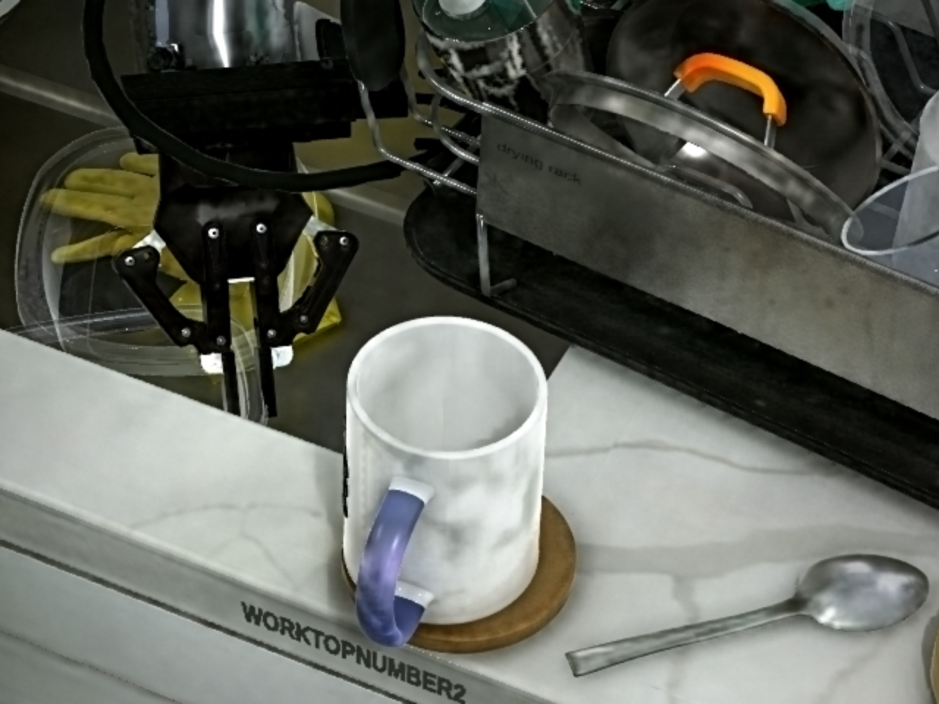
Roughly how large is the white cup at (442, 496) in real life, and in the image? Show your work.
Actual size ≈ 12.4 cm
Opposite edges: (440, 624), (447, 316)
Size in the image = √((447 - 440)² + (624 - 316)²) = 308 px
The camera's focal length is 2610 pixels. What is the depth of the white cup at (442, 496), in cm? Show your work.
Depth = focal length · actual size / size in the image = 2610 · 12.4 / 308 = 105.1 cm
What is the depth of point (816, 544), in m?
1.11
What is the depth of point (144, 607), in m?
1.15
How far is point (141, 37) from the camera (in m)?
1.36
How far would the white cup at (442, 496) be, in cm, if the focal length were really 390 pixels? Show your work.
Depth = focal length · actual size / size in the image = 390 · 12.4 / 308 = 15.7 cm
